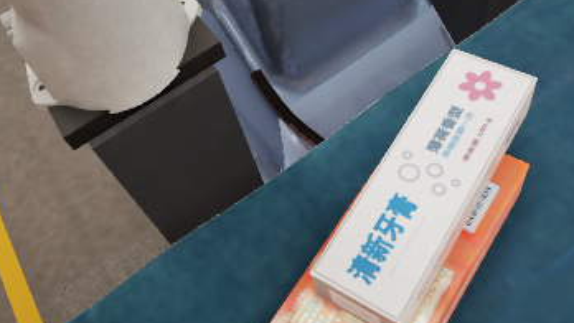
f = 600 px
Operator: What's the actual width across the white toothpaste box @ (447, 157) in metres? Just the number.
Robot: 0.065
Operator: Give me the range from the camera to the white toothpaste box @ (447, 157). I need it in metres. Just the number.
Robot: 0.381
